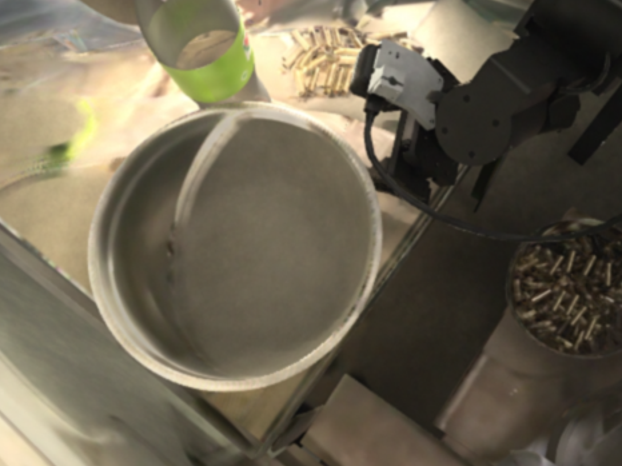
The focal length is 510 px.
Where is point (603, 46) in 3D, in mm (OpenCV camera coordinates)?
(194, -124, 346)

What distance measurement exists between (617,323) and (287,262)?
1.522ft

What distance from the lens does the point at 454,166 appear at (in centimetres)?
48.3

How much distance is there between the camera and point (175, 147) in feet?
1.631

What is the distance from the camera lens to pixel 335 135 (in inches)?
17.66

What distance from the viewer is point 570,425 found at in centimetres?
66.6

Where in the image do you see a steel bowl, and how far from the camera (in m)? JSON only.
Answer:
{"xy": [272, 253], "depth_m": 0.549}

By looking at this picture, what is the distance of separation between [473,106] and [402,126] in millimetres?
122

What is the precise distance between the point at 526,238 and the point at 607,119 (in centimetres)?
70.9

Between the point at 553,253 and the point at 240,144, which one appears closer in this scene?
the point at 240,144

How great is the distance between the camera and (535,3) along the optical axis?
374 mm

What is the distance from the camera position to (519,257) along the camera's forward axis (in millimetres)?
755

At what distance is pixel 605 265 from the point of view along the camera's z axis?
2.312 feet

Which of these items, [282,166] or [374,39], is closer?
[282,166]

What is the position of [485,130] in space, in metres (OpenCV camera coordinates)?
(0.117, -0.069, 0.347)

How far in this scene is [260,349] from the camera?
512 millimetres

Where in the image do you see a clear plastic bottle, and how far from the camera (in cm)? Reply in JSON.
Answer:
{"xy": [192, 42], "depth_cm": 40.3}

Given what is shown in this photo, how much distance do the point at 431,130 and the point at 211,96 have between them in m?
0.201

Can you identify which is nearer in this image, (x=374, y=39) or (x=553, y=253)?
(x=374, y=39)
